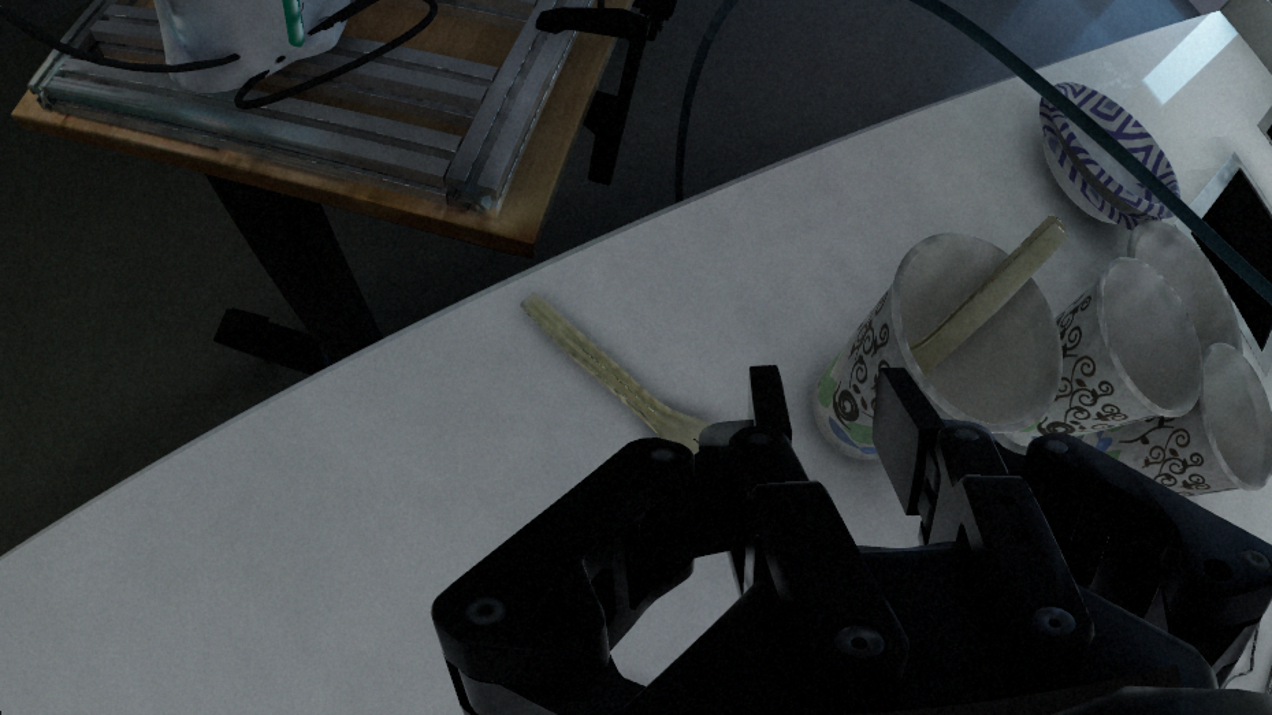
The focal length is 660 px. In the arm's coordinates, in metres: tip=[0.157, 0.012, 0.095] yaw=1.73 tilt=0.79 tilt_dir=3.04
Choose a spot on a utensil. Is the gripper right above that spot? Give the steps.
Utensil: at (928, 354)
Going straight down, the gripper lands at: (685, 497)
Error right in the image ≈ 0.103 m
Error up in the image ≈ 0.062 m
Image right, in the arm's axes = (cos(yaw), sin(yaw)) = (cos(1.73), sin(1.73)) = (-0.159, 0.987)
Image up, in the arm's axes = (-sin(yaw), cos(yaw)) = (-0.987, -0.159)
Move = error right × image right + error up × image up = 0.103 × (-0.159, 0.987) + 0.062 × (-0.987, -0.159) = (-0.078, 0.092) m
New position = tip + move = (0.157, 0.012) + (-0.078, 0.092) = (0.079, 0.104) m
Length of the move = √((-0.078)² + 0.092²) = 0.121 m
Lined up (within 0.02 m)? 0.121 ≥ 0.02, so no
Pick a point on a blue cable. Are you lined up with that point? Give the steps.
Blue cable: at (1223, 250)
Going straight down, the gripper lands at: (685, 497)
Error right in the image ≈ 0.240 m
Error up in the image ≈ 0.095 m
Image right, in the arm's axes = (cos(yaw), sin(yaw)) = (cos(1.73), sin(1.73)) = (-0.159, 0.987)
Image up, in the arm's axes = (-sin(yaw), cos(yaw)) = (-0.987, -0.159)
Move = error right × image right + error up × image up = 0.240 × (-0.159, 0.987) + 0.095 × (-0.987, -0.159) = (-0.132, 0.222) m
New position = tip + move = (0.157, 0.012) + (-0.132, 0.222) = (0.025, 0.234) m
Length of the move = √((-0.132)² + 0.222²) = 0.258 m
Lined up (within 0.02 m)? 0.258 ≥ 0.02, so no
